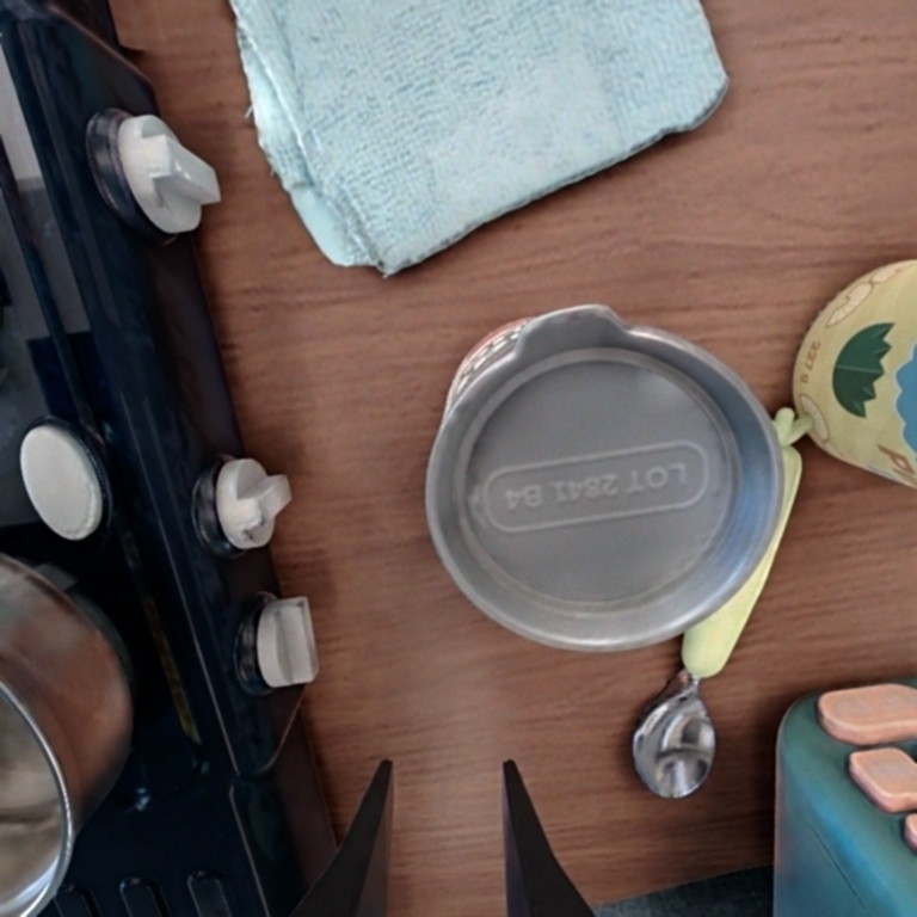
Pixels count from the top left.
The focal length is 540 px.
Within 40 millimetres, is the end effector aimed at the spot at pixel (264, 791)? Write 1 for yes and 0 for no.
0
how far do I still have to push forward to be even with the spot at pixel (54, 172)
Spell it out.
Twelve millimetres.
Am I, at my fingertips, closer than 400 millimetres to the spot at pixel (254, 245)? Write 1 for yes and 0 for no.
1
